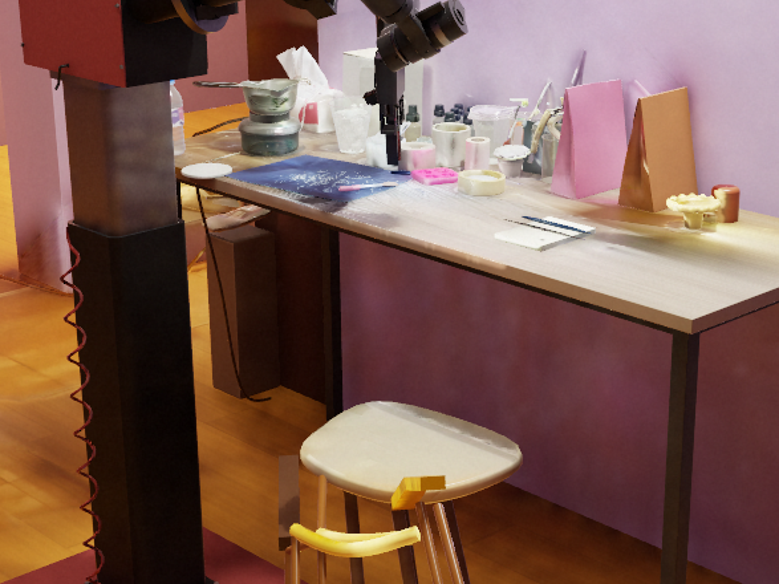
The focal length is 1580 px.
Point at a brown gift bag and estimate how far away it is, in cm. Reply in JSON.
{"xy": [668, 112], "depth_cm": 293.1}
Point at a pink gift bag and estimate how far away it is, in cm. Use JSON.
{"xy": [579, 174], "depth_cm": 300.3}
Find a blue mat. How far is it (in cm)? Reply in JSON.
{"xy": [295, 175], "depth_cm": 317.6}
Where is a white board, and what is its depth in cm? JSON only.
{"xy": [528, 238], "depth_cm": 272.6}
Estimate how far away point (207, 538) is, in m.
3.265
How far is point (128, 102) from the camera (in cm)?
267.5
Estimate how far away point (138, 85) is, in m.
2.580
